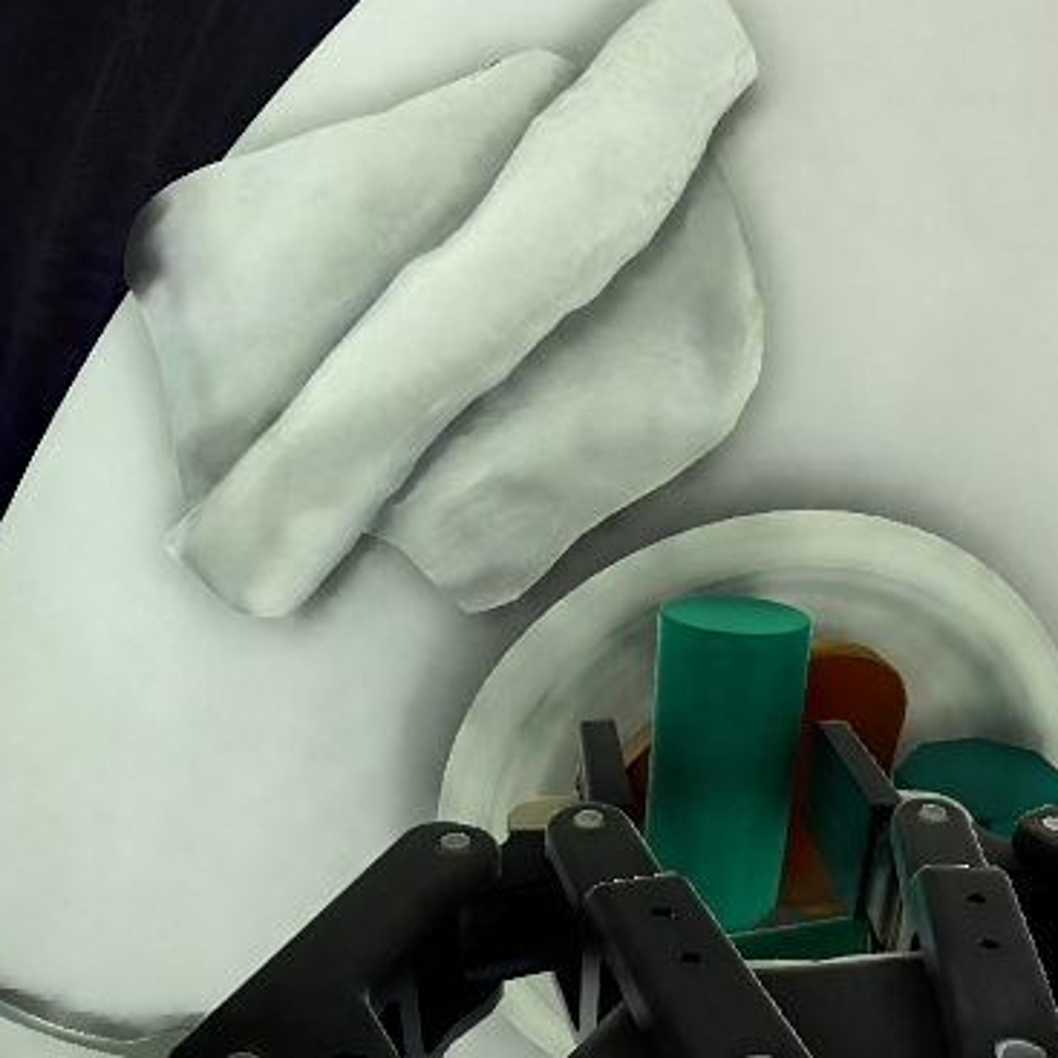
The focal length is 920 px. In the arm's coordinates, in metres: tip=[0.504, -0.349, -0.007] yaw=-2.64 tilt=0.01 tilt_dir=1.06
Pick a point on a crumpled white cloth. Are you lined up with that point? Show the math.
Crumpled white cloth: pixel (321, 289)
Where the gripper would land: (698, 730)
Gap right in the picture: about -0.073 m
Gap up in the picture: about 0.089 m
Picture right, in the arm's axes = (cos(yaw), sin(yaw)) = (cos(-2.64), sin(-2.64)) = (-0.877, -0.481)
Picture up, in the arm's axes = (-sin(yaw), cos(yaw)) = (0.481, -0.877)
Move = gap right * picture right + gap up * picture up = -0.073 * (-0.877, -0.481) + 0.089 * (0.481, -0.877) = (0.107, -0.043) m
New position = tip + move = (0.504, -0.349) + (0.107, -0.043) = (0.611, -0.392) m
Distance to move = sqrt(0.107^2 + (-0.043)^2) = 0.115 m
Lined up (within 0.02 m)? 0.115 >= 0.02, so no
